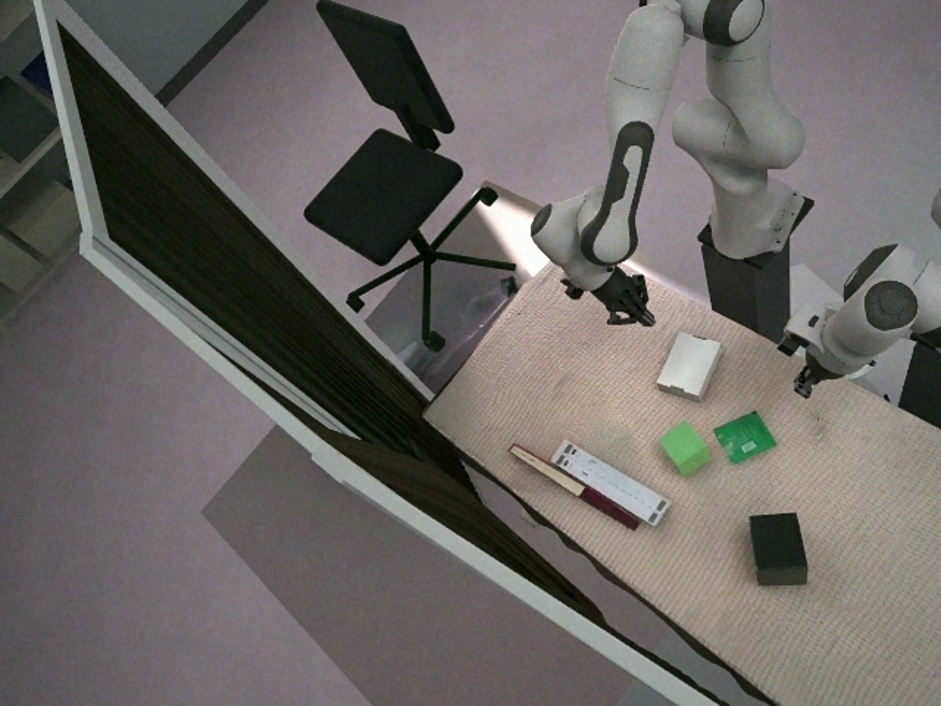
Jaw opening for the green cube? -> approximately 0.07 m
will need to grip the green packet, how wide is it -> approximately 0.09 m
For a 0.2 m opening, is the shallow rectangular box at (688,381) narrow enough? -> yes
Need to know how long the black box at (782,528) is before moving on. -> approximately 0.13 m
Give me the range from the camera to the black box at (782,528). -> approximately 1.38 m
